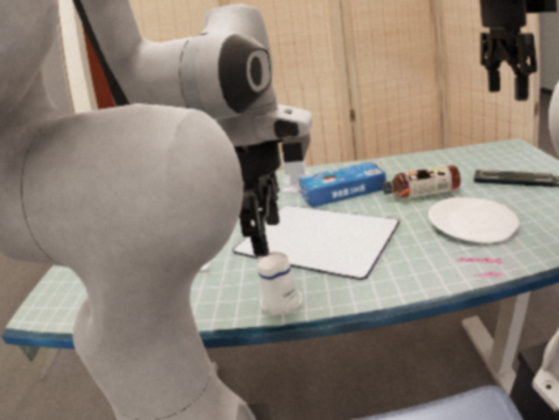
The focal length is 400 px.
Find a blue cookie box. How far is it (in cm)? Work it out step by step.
Pixel: (318, 187)
Edge pixels: (300, 194), (385, 173)
Size in pixels = √((385 - 300)² + (194 - 173)²) = 88 px
Real size ≈ 21.8 cm
Distance from the camera = focal length × real size / size in pixels = 400 × 21.8 / 88 = 99.1 cm
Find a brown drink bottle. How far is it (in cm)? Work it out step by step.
Pixel: (443, 178)
Edge pixels: (391, 187), (460, 175)
Size in pixels = √((460 - 391)² + (187 - 175)²) = 70 px
Real size ≈ 17.2 cm
Distance from the camera = focal length × real size / size in pixels = 400 × 17.2 / 70 = 98.3 cm
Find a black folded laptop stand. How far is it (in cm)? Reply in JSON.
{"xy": [487, 174], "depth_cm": 99.4}
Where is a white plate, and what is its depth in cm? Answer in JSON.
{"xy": [449, 219], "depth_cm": 82.8}
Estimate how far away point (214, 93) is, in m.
0.38
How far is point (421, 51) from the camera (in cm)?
148.0
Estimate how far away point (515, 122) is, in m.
1.29
